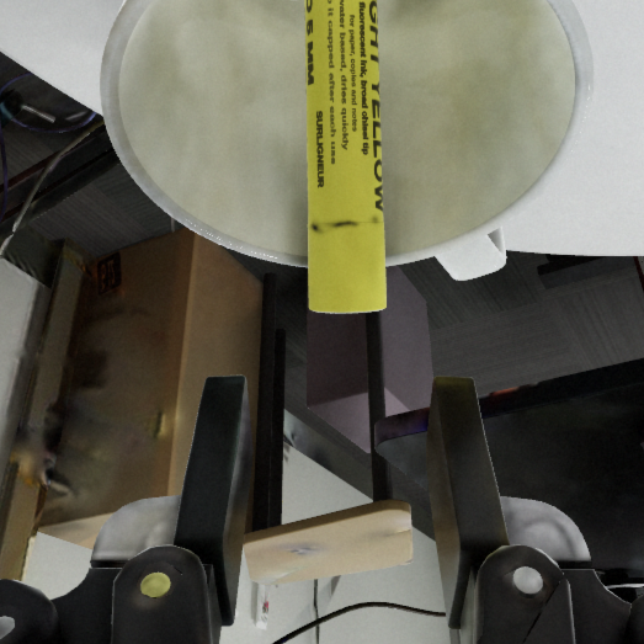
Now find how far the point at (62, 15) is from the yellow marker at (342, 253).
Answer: 130 mm
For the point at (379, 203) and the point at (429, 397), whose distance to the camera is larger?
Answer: The point at (429, 397)
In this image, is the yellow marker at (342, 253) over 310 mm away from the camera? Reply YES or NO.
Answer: NO
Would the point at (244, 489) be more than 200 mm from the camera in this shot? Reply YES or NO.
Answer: NO
